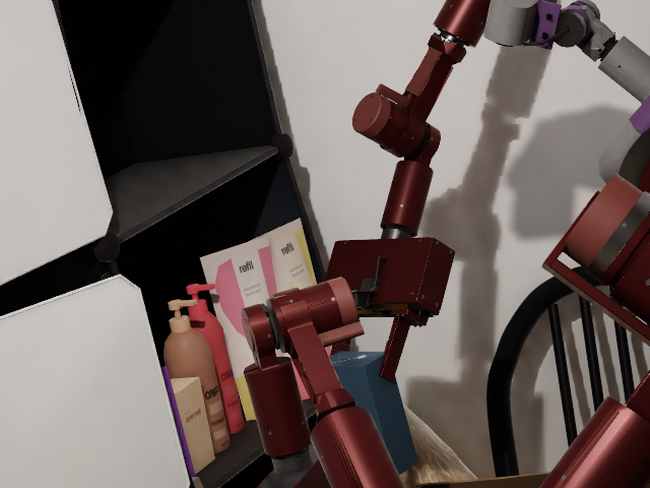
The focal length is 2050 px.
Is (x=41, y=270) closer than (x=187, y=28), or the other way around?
(x=41, y=270)

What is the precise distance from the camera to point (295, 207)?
2.829 meters

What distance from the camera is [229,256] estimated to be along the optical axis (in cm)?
273.6

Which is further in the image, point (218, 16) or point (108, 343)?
point (218, 16)

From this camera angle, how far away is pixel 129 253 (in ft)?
9.573

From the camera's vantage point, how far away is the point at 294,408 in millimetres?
1936

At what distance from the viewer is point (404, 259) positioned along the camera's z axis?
8.006ft

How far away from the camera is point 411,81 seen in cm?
251.5

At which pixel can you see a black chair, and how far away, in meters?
[498,380], 2.784 meters

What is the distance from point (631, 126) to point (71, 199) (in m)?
0.710

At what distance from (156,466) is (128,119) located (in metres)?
0.648

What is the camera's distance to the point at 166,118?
289.9cm

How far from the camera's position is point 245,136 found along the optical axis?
283.7 cm

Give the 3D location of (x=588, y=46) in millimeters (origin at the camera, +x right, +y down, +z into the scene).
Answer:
(275, -206, 2138)

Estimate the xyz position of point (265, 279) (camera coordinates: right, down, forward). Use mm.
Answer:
(-80, 47, 2755)

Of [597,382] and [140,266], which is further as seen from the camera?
[140,266]

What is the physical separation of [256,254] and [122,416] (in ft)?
1.309

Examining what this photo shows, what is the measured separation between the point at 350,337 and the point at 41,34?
663 millimetres

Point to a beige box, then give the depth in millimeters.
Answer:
[196,412], 2615 millimeters
